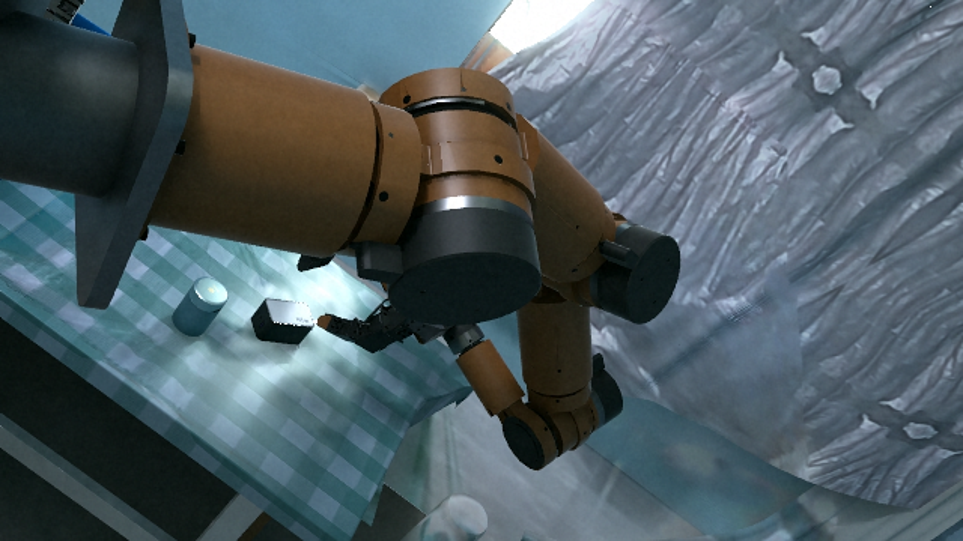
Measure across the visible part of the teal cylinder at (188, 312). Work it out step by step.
Actual size ≈ 4.4 cm
Opposite edges: (177, 305), (209, 326)
Apparent size = √((209 - 177)² + (326 - 305)²) = 38 px
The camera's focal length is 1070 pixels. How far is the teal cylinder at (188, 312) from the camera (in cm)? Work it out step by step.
Depth = focal length · actual size / apparent size = 1070 · 4.4 / 38 = 123.9 cm
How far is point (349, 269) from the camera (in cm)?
206.4
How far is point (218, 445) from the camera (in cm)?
119.2
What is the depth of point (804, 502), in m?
2.007
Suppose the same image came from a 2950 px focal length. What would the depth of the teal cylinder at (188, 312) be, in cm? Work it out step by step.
Depth = focal length · actual size / apparent size = 2950 · 4.4 / 38 = 341.6 cm
